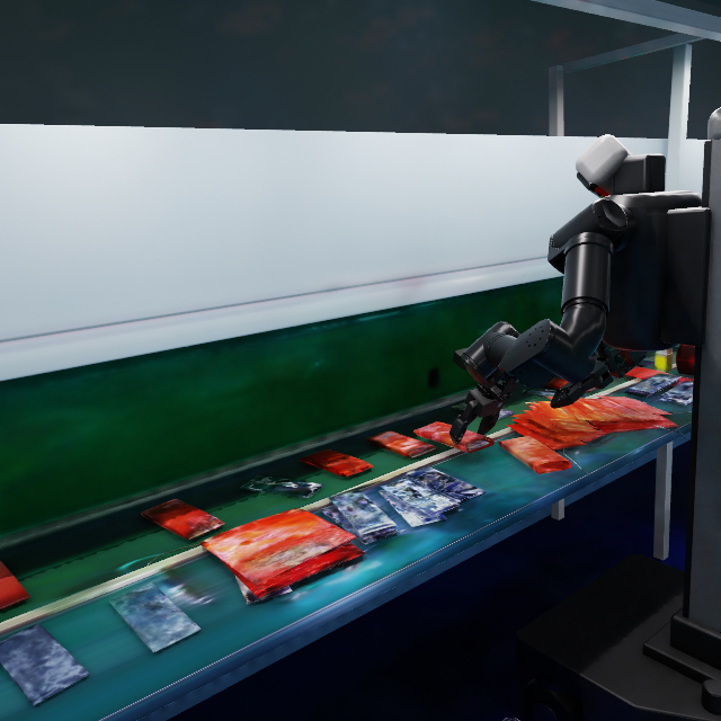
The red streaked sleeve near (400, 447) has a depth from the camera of 1.70 m.
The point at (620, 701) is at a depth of 1.40 m.
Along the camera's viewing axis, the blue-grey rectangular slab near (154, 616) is 1.05 m out.
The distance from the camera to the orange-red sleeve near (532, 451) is 1.60 m.
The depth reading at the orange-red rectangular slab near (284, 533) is 1.27 m.
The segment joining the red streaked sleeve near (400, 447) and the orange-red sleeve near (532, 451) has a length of 0.34 m.
